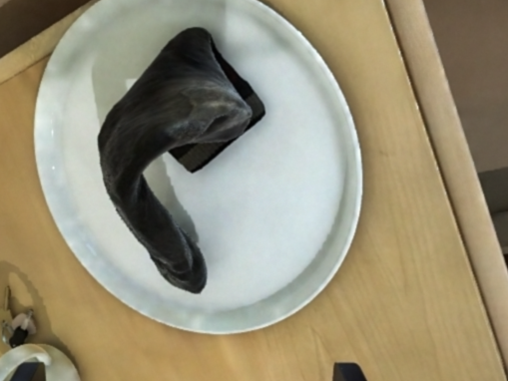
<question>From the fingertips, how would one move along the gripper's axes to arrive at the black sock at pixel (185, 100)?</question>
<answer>0.004 metres left / 0.078 metres up / 0.083 metres forward</answer>
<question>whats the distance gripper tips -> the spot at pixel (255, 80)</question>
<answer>0.185 metres</answer>
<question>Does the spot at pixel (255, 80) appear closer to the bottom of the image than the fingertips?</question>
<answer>no</answer>
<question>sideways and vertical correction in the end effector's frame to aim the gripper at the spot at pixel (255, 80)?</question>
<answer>0.041 metres right / 0.085 metres up</answer>
